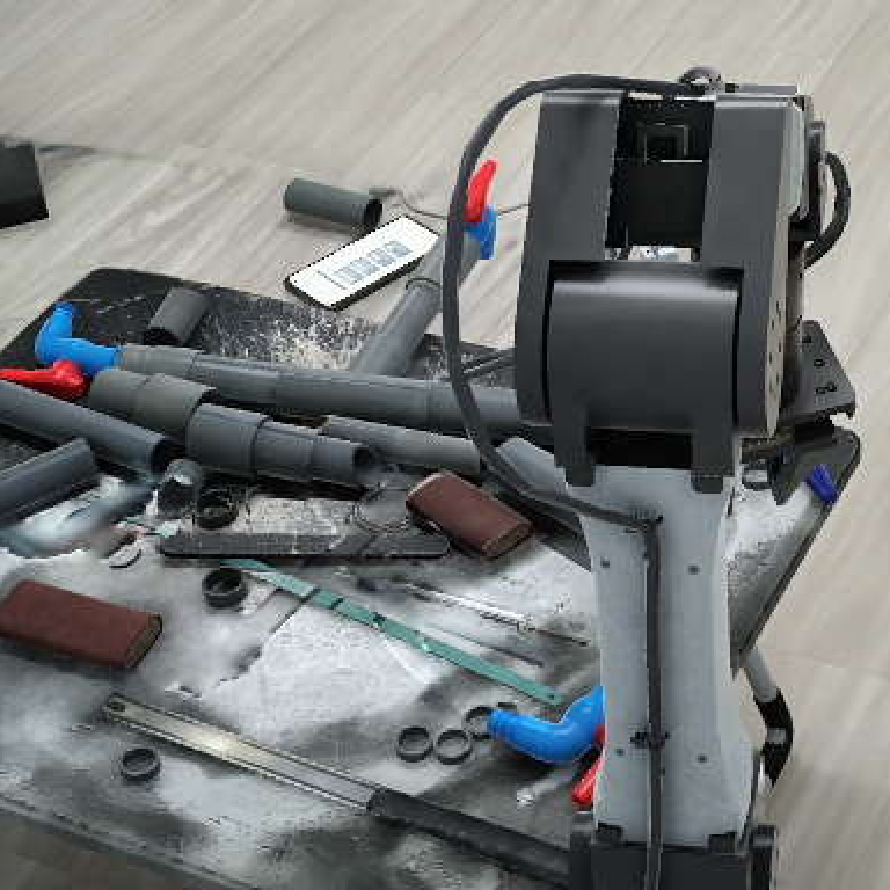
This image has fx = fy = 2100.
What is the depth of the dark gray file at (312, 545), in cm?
129.3
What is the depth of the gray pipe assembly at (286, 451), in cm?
132.2
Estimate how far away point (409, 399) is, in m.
1.343
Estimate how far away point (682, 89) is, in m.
0.798
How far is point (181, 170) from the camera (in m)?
2.143
